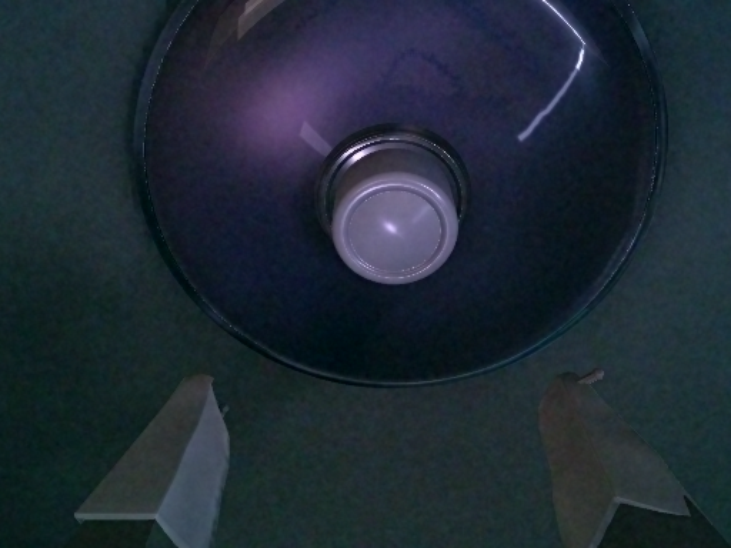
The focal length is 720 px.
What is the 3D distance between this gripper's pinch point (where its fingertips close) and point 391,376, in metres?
0.06

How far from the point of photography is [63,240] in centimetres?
18.0

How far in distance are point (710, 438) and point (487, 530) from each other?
7.5 centimetres

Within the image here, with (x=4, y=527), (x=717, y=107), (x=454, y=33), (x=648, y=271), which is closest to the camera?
(x=454, y=33)

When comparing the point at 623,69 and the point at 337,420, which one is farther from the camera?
the point at 337,420

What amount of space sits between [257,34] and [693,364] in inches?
5.70

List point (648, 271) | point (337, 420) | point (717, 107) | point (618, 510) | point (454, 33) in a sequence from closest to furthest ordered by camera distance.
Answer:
1. point (618, 510)
2. point (454, 33)
3. point (717, 107)
4. point (648, 271)
5. point (337, 420)

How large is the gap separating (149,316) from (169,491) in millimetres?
102

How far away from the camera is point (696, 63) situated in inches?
6.11

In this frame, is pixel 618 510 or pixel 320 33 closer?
pixel 618 510

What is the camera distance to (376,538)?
9.37 inches

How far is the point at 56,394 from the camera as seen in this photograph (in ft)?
0.68

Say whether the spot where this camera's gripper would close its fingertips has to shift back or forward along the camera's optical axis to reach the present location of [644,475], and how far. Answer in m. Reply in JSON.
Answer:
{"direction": "back", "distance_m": 0.027}

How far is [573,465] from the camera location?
10.9cm

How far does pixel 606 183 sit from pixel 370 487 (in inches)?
4.81

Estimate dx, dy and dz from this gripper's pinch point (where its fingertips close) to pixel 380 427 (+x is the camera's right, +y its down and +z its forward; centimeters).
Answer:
(0.1, 2.6, 8.7)

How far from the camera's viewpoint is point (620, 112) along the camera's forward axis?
148 millimetres

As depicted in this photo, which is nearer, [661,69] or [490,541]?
[661,69]

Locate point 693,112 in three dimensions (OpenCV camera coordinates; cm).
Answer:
(7.3, -3.6, 16.1)

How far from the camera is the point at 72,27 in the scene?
0.502 feet

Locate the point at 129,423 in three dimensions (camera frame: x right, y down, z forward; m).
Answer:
(-0.070, 0.044, 0.212)

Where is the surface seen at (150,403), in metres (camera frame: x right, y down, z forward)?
(-0.062, 0.037, 0.208)

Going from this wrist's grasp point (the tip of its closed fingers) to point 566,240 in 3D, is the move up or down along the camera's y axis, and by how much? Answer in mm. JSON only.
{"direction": "up", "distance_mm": 27}

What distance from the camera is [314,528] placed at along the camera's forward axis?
0.773ft

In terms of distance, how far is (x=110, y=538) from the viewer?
91 mm

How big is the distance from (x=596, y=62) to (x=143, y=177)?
0.10 metres

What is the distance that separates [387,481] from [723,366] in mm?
103
